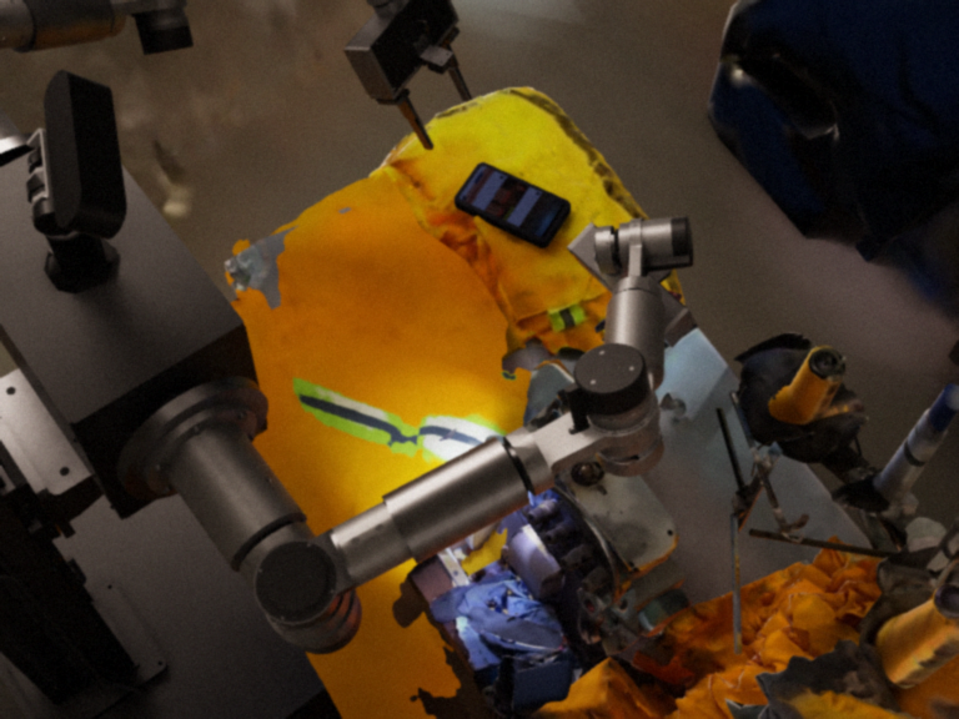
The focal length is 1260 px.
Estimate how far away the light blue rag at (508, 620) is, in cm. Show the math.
Real size ≈ 11.1 cm
Opposite edges: (467, 656), (535, 598)
Size in the image = sqrt((535 - 467)^2 + (656 - 598)^2) = 89 px
Distance from the camera = focal length * real size / size in the image = 1260 * 11.1 / 89 = 157.1 cm
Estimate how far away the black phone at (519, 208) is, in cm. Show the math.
Real size ≈ 15.7 cm
Opposite edges: (464, 182), (560, 227)
Size in the image = sqrt((560 - 464)^2 + (227 - 182)^2) = 106 px
Distance from the camera = focal length * real size / size in the image = 1260 * 15.7 / 106 = 186.6 cm
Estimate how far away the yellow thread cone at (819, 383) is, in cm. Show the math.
Real size ≈ 4.8 cm
Opposite edges: (797, 372), (835, 392)
Size in the image = sqrt((835 - 797)^2 + (392 - 372)^2) = 43 px
Distance from the camera = focal length * real size / size in the image = 1260 * 4.8 / 43 = 140.7 cm
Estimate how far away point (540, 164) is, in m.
1.866
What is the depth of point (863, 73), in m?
2.367
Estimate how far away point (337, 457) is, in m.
1.616
